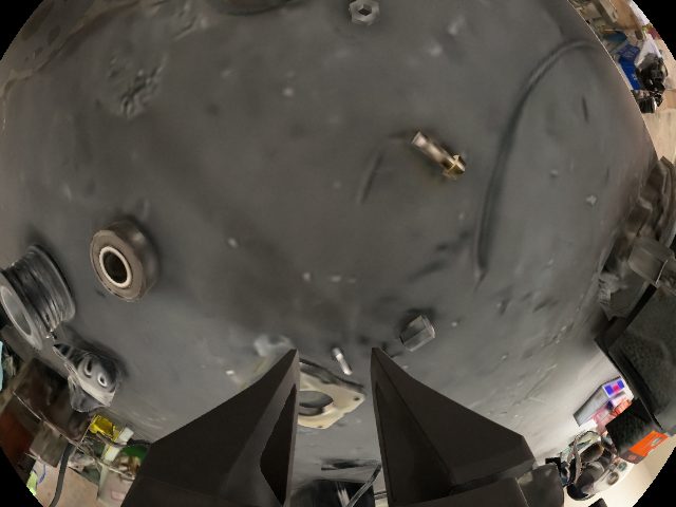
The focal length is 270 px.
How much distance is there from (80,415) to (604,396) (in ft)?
1.88

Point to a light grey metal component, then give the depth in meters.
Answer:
(89, 388), 0.117 meters

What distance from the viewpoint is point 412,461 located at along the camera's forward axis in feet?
0.23

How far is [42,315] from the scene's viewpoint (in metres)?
0.08

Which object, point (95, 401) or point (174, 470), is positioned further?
point (95, 401)

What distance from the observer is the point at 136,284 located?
0.298 ft

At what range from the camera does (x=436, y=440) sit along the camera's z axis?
0.04 metres

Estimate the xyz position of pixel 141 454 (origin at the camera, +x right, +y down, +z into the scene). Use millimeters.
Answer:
(-235, 240, 193)

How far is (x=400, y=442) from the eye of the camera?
0.08 m

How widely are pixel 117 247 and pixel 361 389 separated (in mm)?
135

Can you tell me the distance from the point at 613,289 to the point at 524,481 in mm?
430

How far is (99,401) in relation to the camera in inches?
5.21

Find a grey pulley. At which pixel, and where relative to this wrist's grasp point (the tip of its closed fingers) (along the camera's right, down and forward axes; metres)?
(42, 282), offset (-0.170, -0.029, -0.023)

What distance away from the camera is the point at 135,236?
8.8cm

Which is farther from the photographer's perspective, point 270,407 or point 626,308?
point 626,308

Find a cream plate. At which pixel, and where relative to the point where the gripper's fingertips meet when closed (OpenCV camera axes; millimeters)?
(318, 416), offset (-10, 51, 29)

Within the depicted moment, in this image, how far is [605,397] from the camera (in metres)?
0.16

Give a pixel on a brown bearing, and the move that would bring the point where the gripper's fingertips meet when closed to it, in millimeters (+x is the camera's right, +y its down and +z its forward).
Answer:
[135,246], offset (-79, -48, -23)

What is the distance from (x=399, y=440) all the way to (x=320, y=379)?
53 millimetres

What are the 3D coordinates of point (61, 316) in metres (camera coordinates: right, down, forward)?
(-0.176, 0.040, 0.102)
